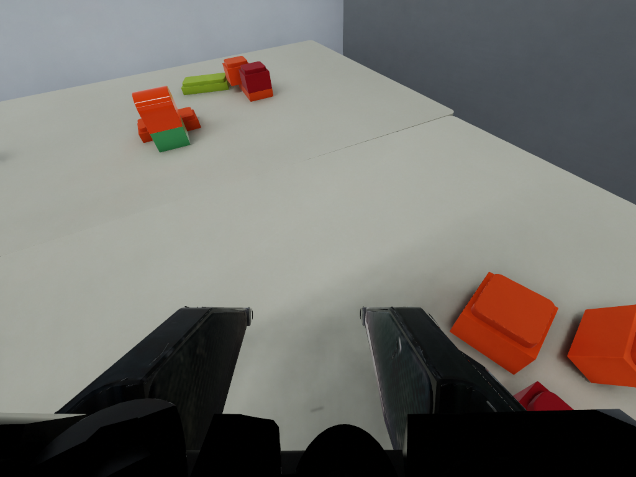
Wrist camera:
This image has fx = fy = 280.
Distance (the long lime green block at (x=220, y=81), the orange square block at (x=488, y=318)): 42.1 cm
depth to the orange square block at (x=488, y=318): 12.4 cm
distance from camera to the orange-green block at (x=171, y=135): 28.3 cm
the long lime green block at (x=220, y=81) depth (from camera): 38.9 cm
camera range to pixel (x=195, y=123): 31.6 cm
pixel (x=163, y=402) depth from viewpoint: 1.4 cm
